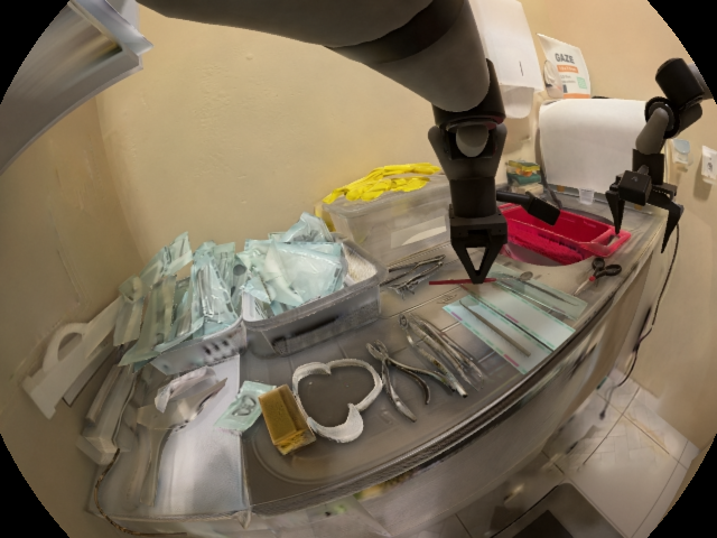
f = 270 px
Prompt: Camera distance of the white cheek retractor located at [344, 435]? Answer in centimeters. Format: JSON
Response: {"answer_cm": 20.6}

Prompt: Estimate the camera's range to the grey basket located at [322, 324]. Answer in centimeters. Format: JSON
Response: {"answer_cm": 33.7}

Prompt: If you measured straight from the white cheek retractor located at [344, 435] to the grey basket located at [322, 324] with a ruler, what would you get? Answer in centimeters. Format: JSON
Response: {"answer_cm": 15.4}

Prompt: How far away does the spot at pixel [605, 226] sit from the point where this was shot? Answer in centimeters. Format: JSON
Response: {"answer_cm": 44.9}

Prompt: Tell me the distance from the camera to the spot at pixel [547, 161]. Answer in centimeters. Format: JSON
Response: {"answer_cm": 71.6}

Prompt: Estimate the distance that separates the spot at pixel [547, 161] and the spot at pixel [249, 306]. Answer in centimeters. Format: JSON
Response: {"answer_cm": 96.3}

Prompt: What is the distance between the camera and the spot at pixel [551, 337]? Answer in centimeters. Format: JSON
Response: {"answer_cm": 25.3}

